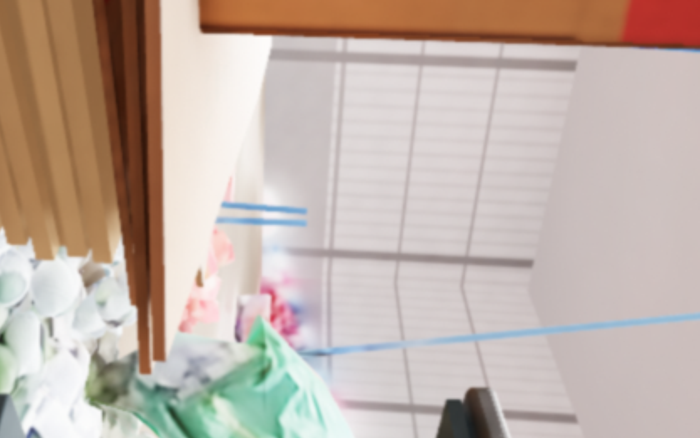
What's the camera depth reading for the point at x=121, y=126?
approximately 0.220 m
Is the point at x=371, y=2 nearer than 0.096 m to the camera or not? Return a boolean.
false
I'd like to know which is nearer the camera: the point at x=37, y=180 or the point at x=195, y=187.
the point at x=195, y=187
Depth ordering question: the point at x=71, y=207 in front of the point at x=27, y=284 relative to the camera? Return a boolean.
true
